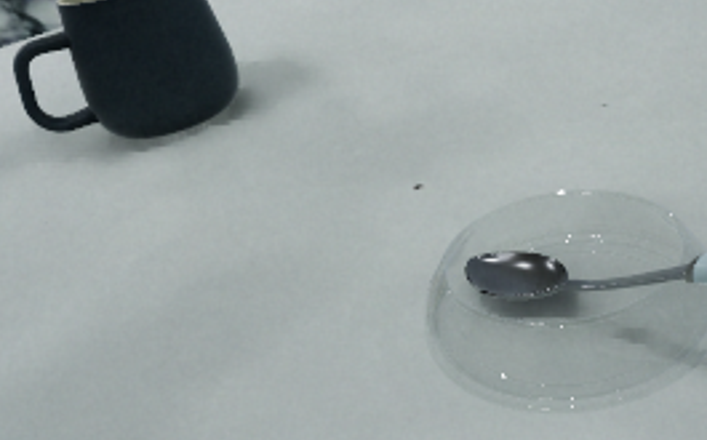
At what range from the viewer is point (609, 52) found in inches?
17.54

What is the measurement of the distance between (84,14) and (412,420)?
1.133 ft

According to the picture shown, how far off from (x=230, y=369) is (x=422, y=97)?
0.235m

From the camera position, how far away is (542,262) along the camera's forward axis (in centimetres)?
26.4

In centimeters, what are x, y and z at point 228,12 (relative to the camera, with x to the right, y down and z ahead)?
(-11.8, -20.1, 79.8)

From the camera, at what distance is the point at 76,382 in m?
0.290

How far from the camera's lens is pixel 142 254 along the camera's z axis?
1.206ft

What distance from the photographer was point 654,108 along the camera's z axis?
36.5 centimetres

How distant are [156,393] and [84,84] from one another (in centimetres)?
28.4

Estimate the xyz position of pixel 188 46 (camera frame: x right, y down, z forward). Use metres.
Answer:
(-0.095, -0.101, 0.485)

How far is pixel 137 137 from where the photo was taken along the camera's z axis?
1.660ft

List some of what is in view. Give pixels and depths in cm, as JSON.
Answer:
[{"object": "cup", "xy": [126, 36], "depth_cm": 47.2}, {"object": "spoon", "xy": [516, 281], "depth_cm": 26.4}]

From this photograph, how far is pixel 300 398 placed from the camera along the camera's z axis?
9.74 inches

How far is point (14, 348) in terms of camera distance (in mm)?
323
